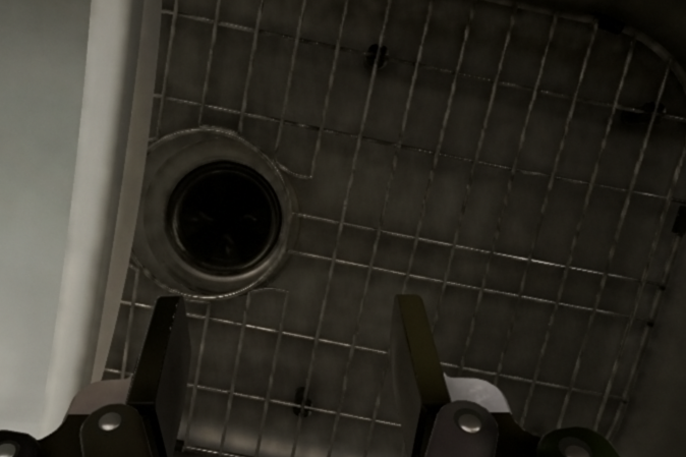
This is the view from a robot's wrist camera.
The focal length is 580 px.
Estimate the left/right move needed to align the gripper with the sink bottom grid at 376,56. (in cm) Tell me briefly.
Roughly 5.5 centimeters to the right.

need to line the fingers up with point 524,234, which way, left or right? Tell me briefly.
Point 524,234? right.

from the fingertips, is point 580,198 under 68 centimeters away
Yes

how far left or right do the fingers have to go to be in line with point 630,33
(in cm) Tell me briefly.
Best guess: 22.0 centimeters to the right.

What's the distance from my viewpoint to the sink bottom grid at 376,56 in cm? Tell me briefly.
About 38.3 centimeters from the camera.

